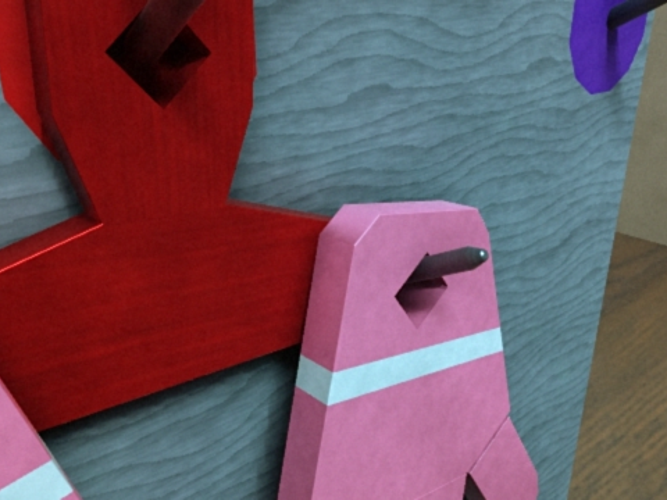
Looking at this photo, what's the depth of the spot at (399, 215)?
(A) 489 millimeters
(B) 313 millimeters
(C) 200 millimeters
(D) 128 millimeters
(D) 128 millimeters
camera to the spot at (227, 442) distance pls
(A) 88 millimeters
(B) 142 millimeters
(B) 142 millimeters
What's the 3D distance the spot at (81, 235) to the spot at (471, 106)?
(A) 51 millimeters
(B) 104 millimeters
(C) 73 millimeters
(B) 104 millimeters
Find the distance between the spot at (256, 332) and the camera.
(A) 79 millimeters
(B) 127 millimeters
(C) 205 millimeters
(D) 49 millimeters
(B) 127 millimeters
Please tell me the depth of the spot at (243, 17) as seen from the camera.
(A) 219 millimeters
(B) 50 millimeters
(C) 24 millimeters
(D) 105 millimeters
(D) 105 millimeters
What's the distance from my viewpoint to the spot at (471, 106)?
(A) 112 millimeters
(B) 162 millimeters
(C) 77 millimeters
(B) 162 millimeters
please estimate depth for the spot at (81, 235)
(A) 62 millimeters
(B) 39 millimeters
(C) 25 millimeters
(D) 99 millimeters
(D) 99 millimeters
